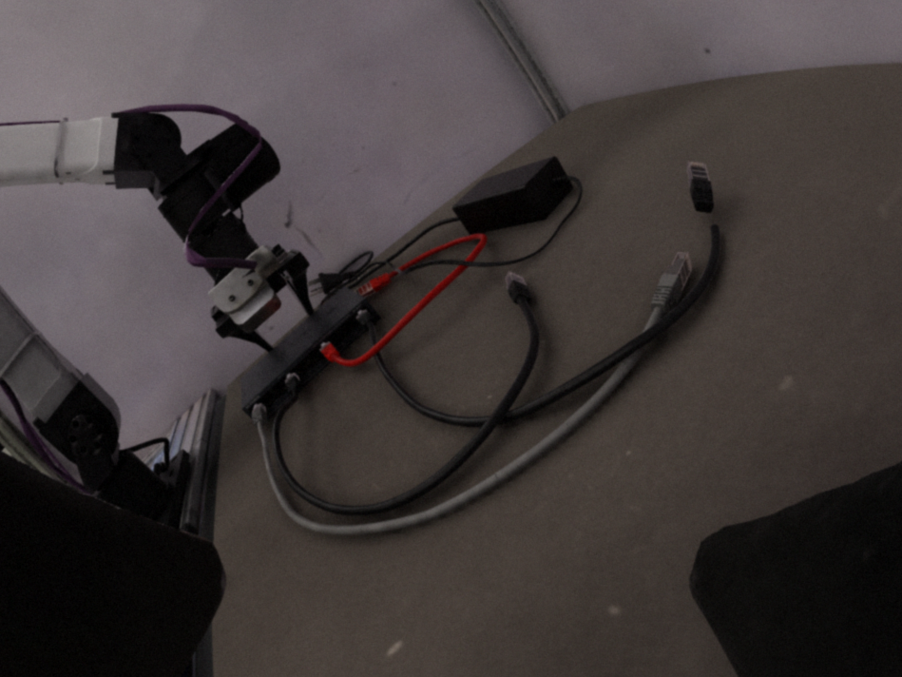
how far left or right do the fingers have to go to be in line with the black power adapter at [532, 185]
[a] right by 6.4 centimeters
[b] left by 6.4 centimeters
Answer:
[a]
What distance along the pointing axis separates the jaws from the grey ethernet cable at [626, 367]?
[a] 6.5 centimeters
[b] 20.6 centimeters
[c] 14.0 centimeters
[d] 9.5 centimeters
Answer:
[c]
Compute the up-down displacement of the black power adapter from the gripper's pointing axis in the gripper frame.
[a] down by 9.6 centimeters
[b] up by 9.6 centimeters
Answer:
[b]
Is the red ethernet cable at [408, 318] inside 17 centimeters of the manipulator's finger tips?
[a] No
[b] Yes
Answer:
[a]
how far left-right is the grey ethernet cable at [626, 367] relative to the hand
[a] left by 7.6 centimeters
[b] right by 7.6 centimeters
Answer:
[b]
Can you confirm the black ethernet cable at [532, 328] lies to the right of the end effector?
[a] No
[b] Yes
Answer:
[b]
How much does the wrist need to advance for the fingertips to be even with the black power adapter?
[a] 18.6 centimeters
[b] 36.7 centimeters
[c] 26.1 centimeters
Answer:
[b]
